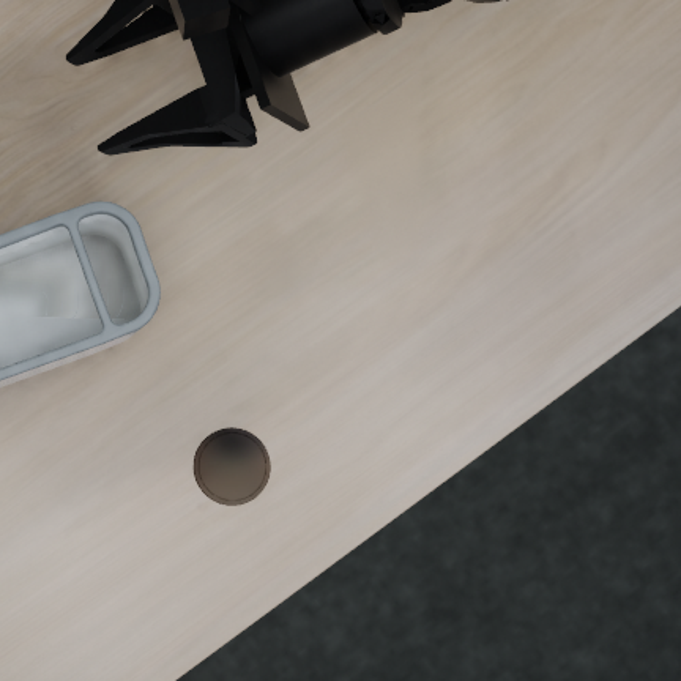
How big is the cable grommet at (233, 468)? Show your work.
True size: about 4.8 cm
Opposite edges: (204, 439), (259, 494)
Size in pixels = sqrt((259 - 204)^2 + (494 - 439)^2) = 78 px
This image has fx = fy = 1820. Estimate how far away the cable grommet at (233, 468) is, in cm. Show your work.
Depth = focal length * true size / size in pixels = 1820 * 4.8 / 78 = 112.0 cm
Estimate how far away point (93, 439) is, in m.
1.131
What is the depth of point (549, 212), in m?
1.160
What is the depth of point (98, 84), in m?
1.150
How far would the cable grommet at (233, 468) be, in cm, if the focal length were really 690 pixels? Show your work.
Depth = focal length * true size / size in pixels = 690 * 4.8 / 78 = 42.5 cm
